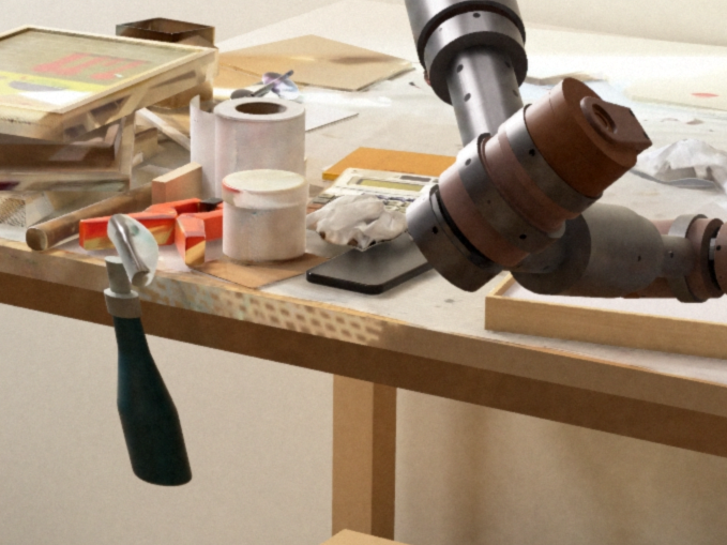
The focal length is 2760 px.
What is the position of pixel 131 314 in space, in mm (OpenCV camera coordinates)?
(-197, 35, 2337)

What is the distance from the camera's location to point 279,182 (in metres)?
2.371

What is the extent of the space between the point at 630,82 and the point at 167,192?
0.700m

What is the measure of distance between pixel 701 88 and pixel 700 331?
2.796 feet

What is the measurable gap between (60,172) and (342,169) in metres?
0.294

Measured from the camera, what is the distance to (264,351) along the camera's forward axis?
243.9cm

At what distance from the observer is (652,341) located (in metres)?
2.170

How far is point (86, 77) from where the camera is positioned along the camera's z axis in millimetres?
2606

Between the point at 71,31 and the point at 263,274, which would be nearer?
the point at 263,274

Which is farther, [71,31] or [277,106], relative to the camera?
[71,31]

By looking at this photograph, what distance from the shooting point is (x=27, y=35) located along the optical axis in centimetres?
277.1

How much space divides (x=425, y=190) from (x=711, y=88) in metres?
0.548

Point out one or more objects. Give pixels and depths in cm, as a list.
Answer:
- spray bottle (170,460): 243.8 cm
- white round jar (261,241): 235.6 cm

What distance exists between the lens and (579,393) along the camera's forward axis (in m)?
2.284

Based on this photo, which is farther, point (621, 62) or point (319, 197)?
point (621, 62)

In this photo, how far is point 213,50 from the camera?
2700 millimetres

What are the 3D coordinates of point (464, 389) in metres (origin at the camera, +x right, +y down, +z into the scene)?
(0.085, 0.099, 2.342)

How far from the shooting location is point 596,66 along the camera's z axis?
3.053 meters
